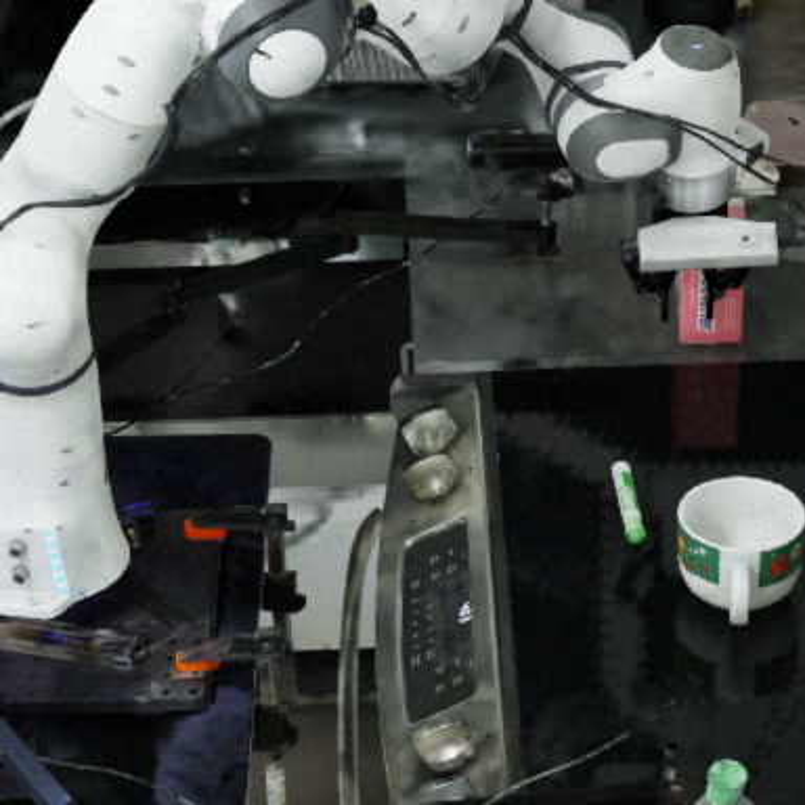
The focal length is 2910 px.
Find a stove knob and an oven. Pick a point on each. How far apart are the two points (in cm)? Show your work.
Stove knob: at (426, 479), depth ≈ 296.9 cm
Oven: at (365, 533), depth ≈ 315.7 cm
Gap in the image plane ≈ 9.7 cm
Depth gap = 315.7 - 296.9 = 18.8 cm
Distance = √(gap in the image plane² + depth gap²) = √(9.7² + 18.8²) = 21.2 cm
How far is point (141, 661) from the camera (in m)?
2.76
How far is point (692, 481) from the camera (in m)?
2.96
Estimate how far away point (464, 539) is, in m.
2.90
